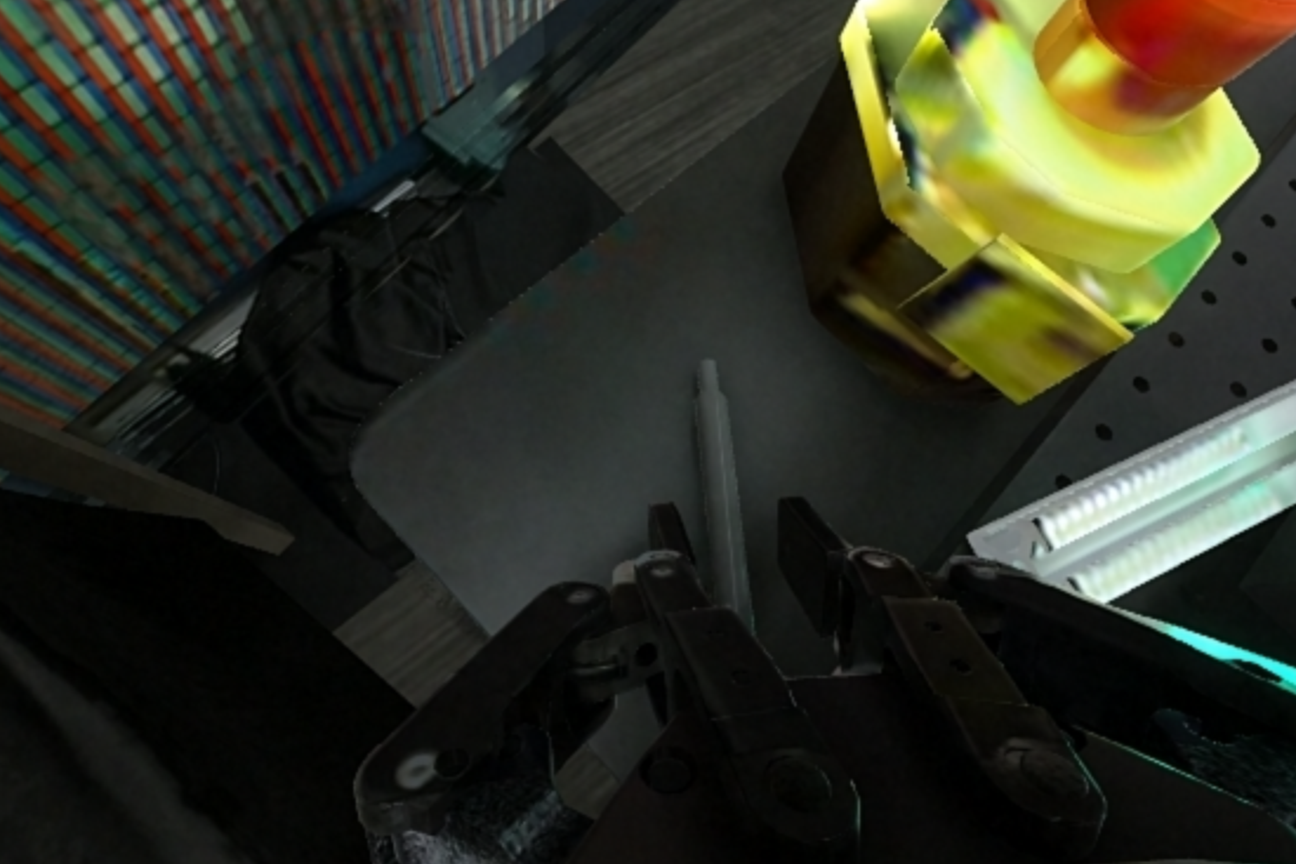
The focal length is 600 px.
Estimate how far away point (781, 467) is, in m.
0.194
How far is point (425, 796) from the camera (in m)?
0.076
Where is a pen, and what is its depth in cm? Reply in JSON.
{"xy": [724, 587], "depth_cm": 17.1}
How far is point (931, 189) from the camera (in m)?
0.149
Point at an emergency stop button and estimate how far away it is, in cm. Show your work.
Position in the image: (1056, 118)
Opposite edges: (850, 17), (1225, 200)
Span in pixels = √((1225 - 850)² + (200 - 17)²) = 417 px
True span ≈ 10.1 cm
Distance = focal length × true span / span in pixels = 600 × 10.1 / 417 = 14.5 cm
